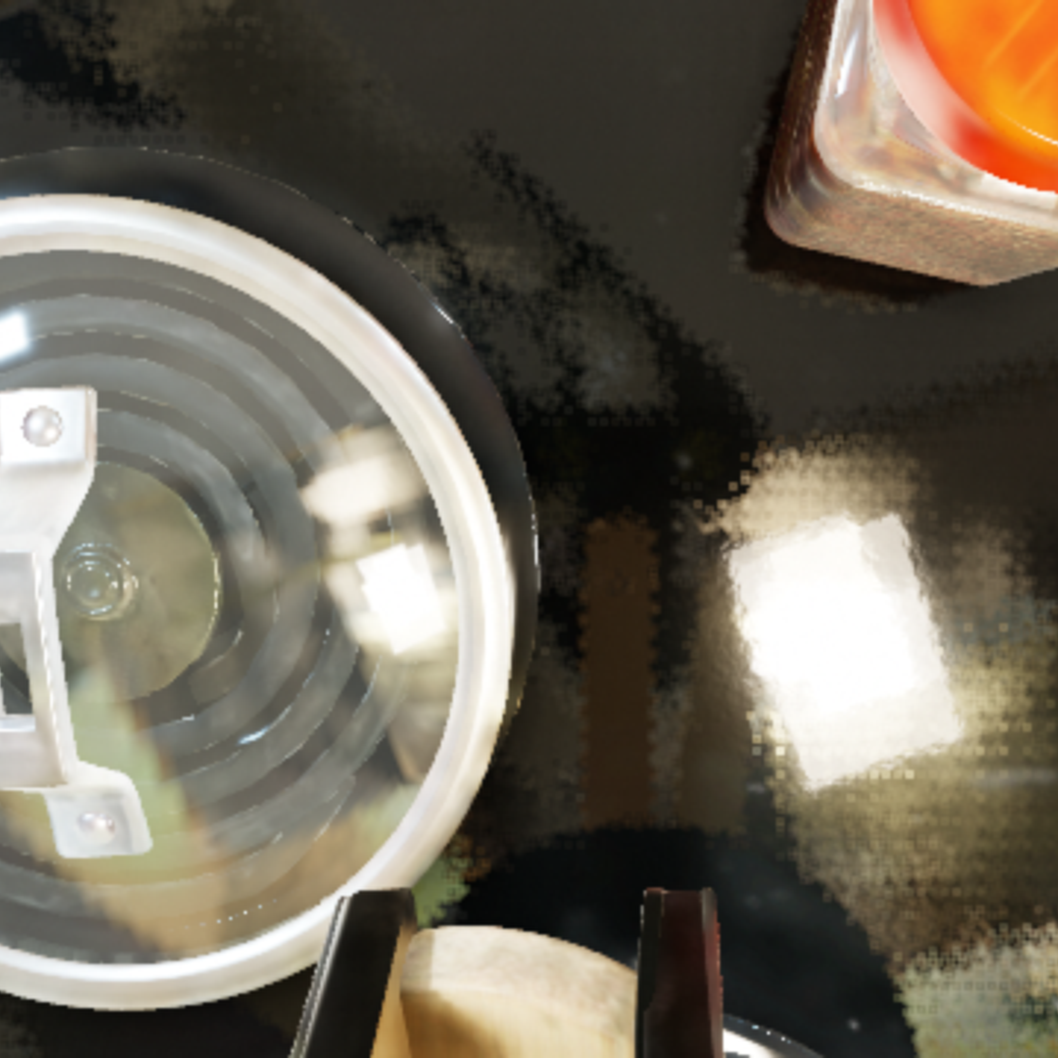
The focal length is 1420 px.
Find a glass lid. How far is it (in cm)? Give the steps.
Pixel: (210, 592)
Edges: (111, 197), (111, 1008)
Apparent size = 1008 - 197 = 811 px
Actual size ≈ 17.5 cm
Distance from the camera = focal length · actual size / apparent size = 1420 · 17.5 / 811 = 30.6 cm
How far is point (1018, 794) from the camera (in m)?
0.324
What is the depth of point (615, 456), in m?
0.316
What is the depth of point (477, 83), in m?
0.307
